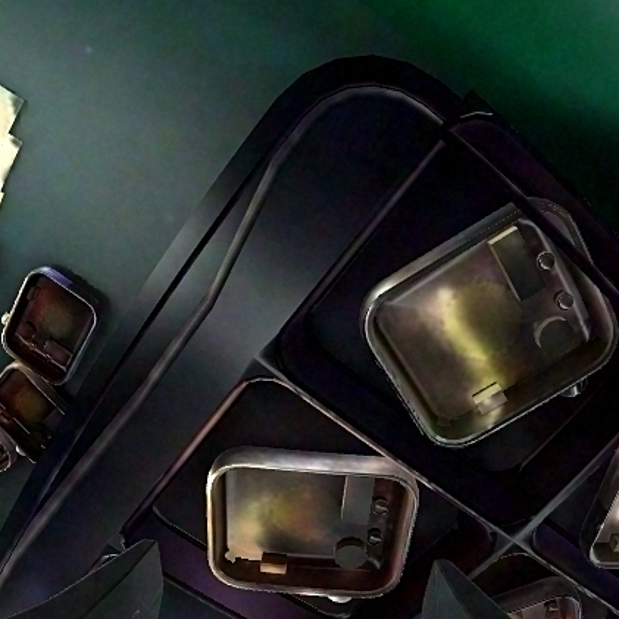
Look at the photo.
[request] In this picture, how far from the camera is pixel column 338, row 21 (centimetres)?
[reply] 18.6
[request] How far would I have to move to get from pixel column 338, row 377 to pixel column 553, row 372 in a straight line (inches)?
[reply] 1.7
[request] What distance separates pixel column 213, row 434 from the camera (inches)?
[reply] 4.6
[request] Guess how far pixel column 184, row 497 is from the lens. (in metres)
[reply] 0.122
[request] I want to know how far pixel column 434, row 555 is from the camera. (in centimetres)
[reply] 12.2
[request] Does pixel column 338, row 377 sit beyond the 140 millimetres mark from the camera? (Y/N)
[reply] N
